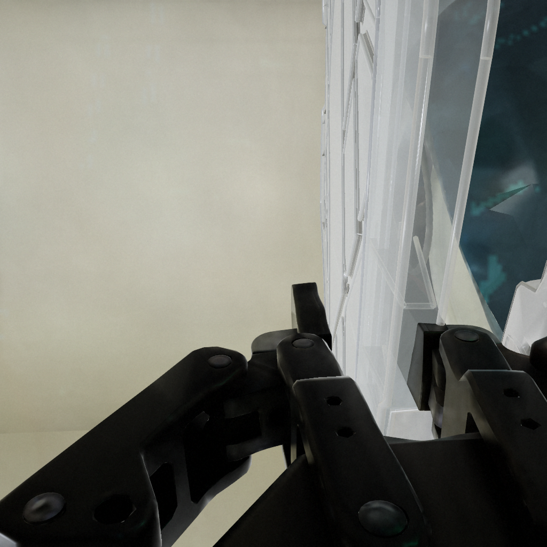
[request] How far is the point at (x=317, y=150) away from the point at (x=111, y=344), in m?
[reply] They're about 0.996 m apart.
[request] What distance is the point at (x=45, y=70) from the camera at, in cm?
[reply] The depth is 123.8 cm.
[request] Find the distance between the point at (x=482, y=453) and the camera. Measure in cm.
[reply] Maybe 9.6 cm.
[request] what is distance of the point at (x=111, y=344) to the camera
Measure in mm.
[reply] I'd say 1952 mm.
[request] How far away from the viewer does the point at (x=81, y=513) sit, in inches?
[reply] Maybe 3.2 in.
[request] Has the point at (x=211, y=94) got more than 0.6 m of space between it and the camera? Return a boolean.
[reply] true
